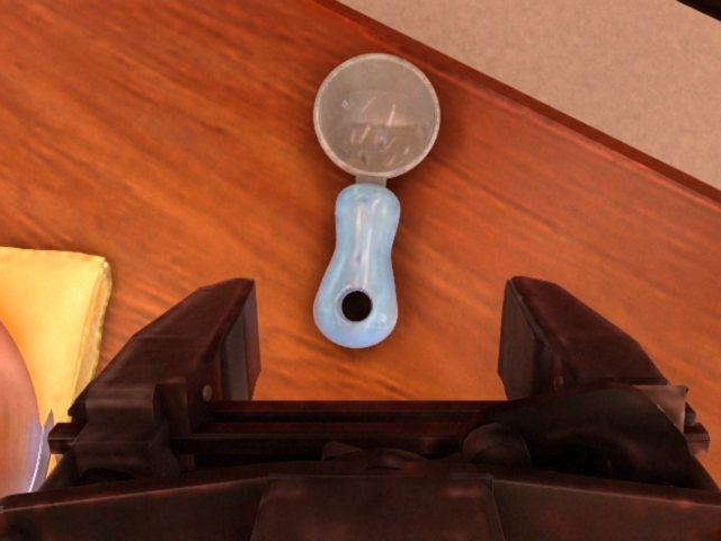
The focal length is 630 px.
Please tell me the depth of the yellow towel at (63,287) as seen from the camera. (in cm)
~18.7 cm
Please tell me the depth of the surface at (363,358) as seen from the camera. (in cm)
~18.6 cm
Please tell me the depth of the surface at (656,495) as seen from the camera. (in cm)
~7.7 cm
